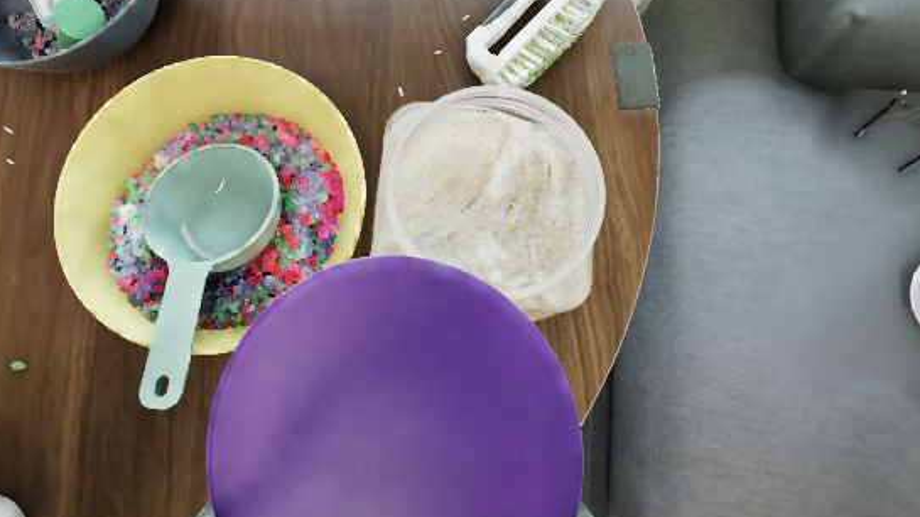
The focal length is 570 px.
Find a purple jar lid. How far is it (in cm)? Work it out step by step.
Location: (434, 445)
Opposite edges: (207, 432), (580, 432)
Size in pixels = 580 − 207 = 373 px
Real size ≈ 9.1 cm
Depth = focal length × real size / size in pixels = 570 × 9.1 / 373 = 13.9 cm
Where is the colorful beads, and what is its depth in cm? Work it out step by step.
Location: (311, 227)
Opposite edges: (285, 224), (334, 241)
Size in pixels = √((334 − 285)² + (241 − 224)²) = 52 px
Real size ≈ 3.2 cm
Depth = focal length × real size / size in pixels = 570 × 3.2 / 52 = 35.1 cm
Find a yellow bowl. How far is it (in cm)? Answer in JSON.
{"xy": [80, 203], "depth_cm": 33.4}
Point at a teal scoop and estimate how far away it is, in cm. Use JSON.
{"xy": [218, 227], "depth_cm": 35.9}
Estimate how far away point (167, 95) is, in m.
0.35
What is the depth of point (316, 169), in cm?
35.6
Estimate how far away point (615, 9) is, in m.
0.42
